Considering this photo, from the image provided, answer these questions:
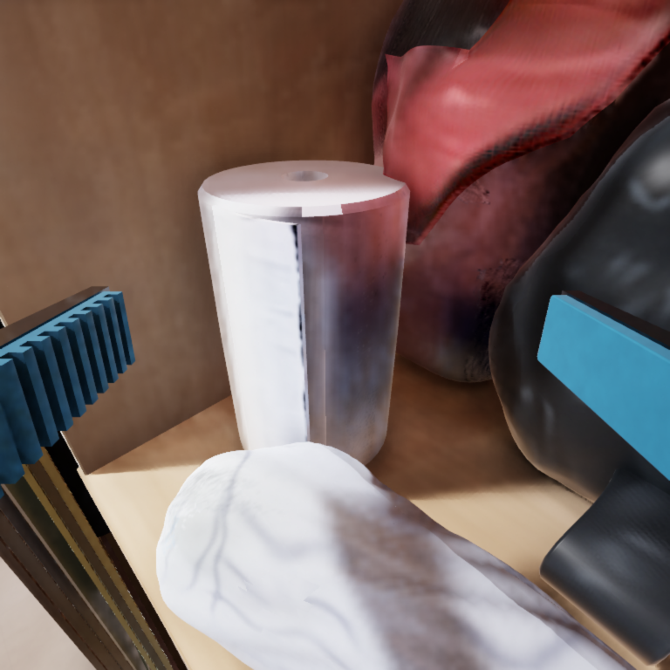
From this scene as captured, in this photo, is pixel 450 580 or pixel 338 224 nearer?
pixel 450 580

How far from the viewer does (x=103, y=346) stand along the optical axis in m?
0.078

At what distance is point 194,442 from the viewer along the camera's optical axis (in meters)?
0.215

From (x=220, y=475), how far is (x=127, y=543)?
86mm

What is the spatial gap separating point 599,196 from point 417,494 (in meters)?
0.139

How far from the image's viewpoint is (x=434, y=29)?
172 mm

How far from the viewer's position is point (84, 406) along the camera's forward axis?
7.1 cm

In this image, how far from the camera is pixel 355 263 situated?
5.38 inches

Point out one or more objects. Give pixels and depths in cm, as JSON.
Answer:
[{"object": "white paper roll", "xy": [311, 303], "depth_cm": 14.0}]

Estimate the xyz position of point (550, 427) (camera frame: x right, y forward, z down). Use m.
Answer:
(0.084, 0.159, 0.036)

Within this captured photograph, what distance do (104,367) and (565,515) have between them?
191 millimetres

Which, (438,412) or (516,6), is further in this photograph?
(438,412)

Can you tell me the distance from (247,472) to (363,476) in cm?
3.8

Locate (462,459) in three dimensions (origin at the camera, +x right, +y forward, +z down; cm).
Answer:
(6.4, 20.4, 6.2)

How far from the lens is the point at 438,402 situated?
0.239m

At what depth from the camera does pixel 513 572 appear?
0.365 ft

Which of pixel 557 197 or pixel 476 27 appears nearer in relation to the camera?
pixel 476 27

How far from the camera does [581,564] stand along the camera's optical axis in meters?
0.122
